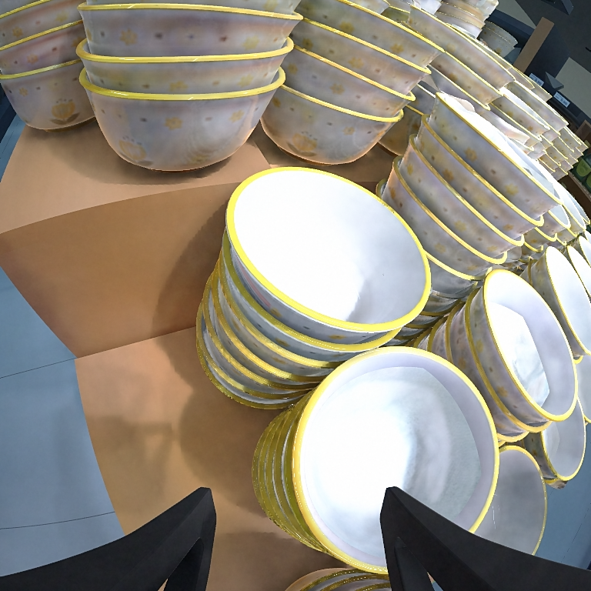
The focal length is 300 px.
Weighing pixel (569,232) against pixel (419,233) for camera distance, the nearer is pixel (419,233).
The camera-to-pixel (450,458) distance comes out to 15.2 cm.
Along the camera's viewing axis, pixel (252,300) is 13.9 cm out.
